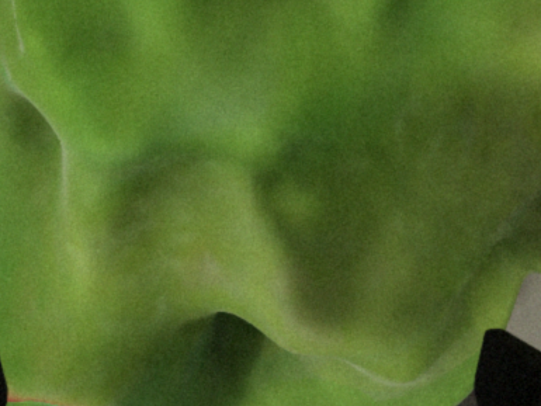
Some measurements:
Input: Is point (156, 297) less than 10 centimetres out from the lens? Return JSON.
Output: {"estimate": false}
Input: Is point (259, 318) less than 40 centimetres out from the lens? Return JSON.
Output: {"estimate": true}
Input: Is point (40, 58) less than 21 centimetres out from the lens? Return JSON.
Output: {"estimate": true}
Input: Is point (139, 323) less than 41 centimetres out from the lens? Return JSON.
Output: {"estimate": true}
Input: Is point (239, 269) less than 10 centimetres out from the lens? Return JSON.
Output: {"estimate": false}
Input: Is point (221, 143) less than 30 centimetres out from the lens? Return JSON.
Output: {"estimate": true}
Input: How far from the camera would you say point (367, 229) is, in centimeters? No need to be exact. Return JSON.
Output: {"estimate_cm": 20}
